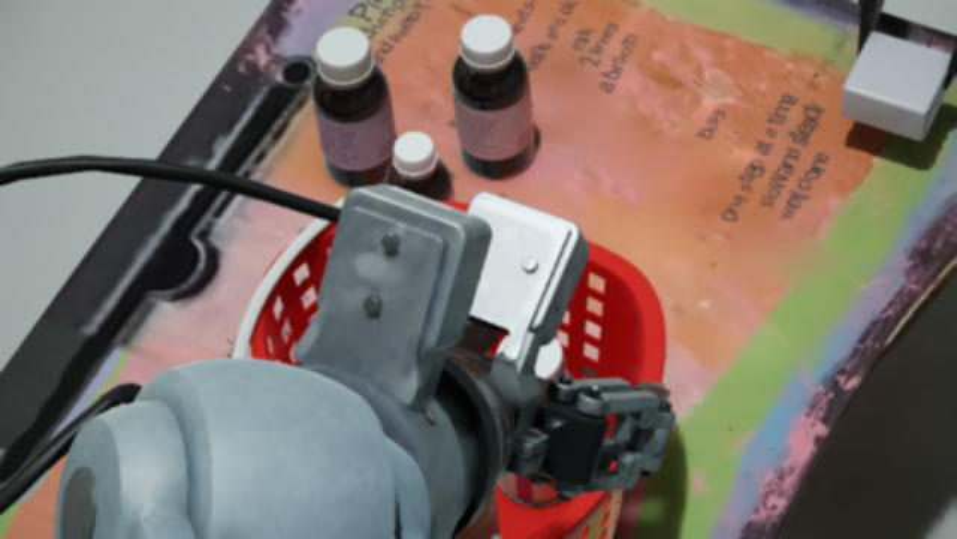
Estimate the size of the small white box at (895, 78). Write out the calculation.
Actual span ≈ 5.3 cm
Opposite edges: (853, 65), (944, 94)
Span in the image = sqrt((944 - 853)^2 + (94 - 65)^2) = 96 px
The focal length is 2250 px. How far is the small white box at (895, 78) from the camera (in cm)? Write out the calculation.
Distance = focal length * actual span / span in the image = 2250 * 5.3 / 96 = 124.2 cm
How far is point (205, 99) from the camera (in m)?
1.300
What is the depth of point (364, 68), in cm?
118.6
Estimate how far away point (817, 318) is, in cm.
118.4
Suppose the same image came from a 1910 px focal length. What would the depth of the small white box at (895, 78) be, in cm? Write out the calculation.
Distance = focal length * actual span / span in the image = 1910 * 5.3 / 96 = 105.4 cm
